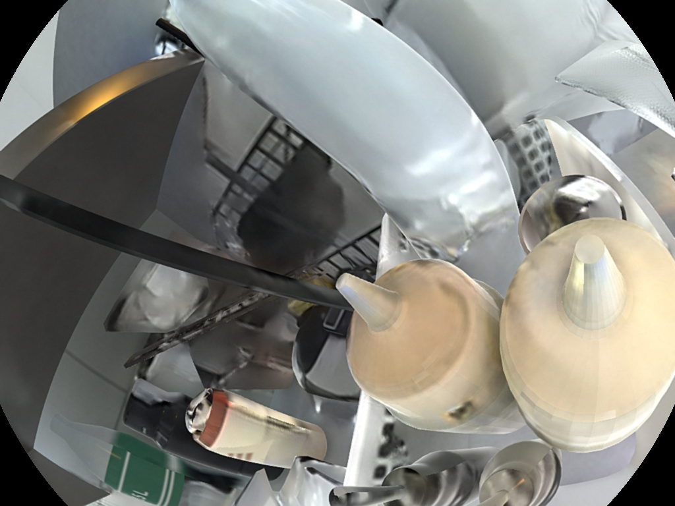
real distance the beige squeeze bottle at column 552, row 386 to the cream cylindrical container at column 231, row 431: 254 millimetres
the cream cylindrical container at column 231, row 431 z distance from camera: 186 millimetres
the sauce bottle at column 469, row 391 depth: 63 millimetres
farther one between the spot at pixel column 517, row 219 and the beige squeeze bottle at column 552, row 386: the spot at pixel column 517, row 219
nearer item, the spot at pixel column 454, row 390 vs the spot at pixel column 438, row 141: the spot at pixel column 454, row 390
